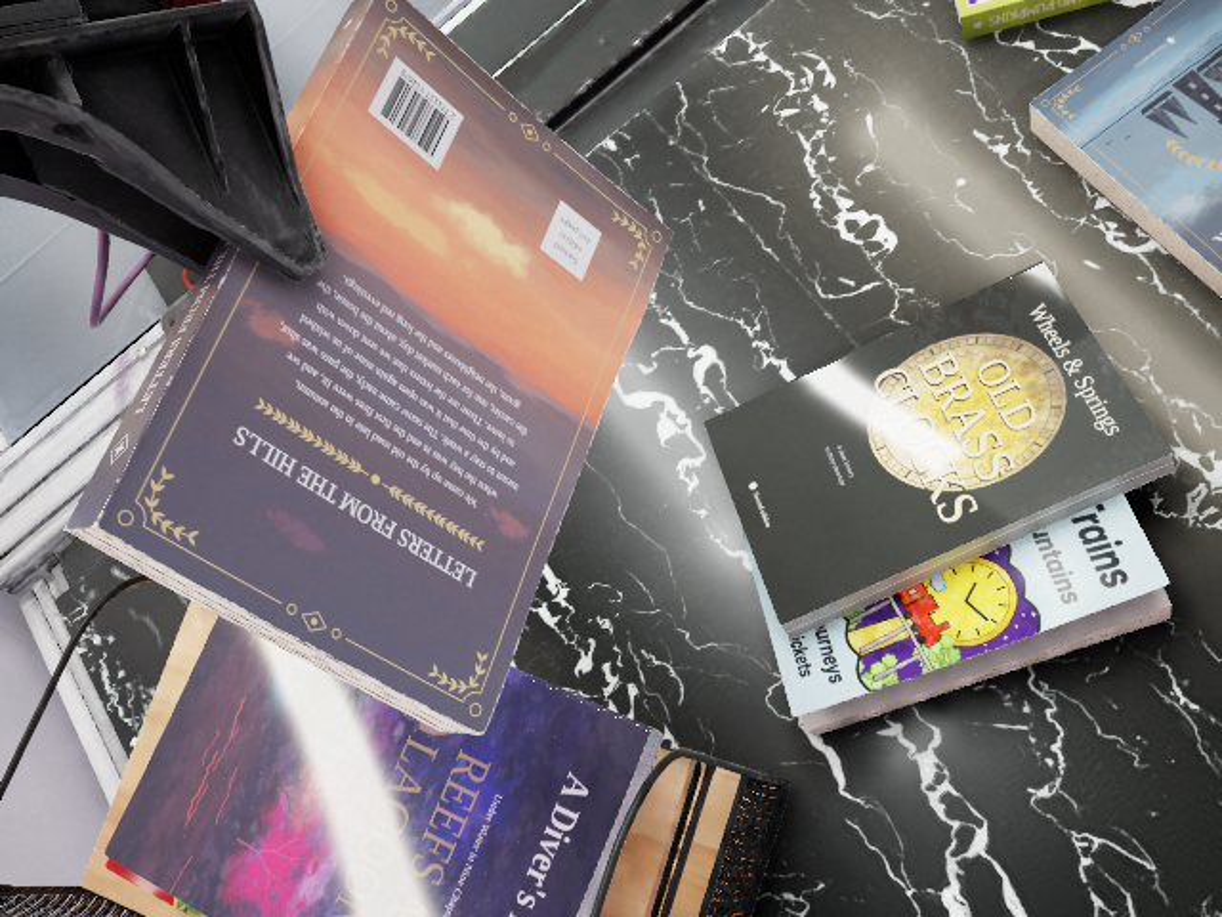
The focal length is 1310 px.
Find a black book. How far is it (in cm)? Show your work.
Pixel: (902, 491)
Endpoints: (742, 526), (1113, 363)
Apparent span = √((1113 - 742)² + (526 - 363)²) = 405 px
True span ≈ 21.6 cm
Distance from the camera = focal length × true span / apparent span = 1310 × 21.6 / 405 = 69.9 cm
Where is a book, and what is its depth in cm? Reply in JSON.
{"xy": [333, 436], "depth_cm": 41.0}
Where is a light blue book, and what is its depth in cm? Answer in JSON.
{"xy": [915, 646], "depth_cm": 68.0}
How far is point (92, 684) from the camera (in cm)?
92.8
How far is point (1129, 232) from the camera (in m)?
0.759
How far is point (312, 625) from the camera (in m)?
0.397
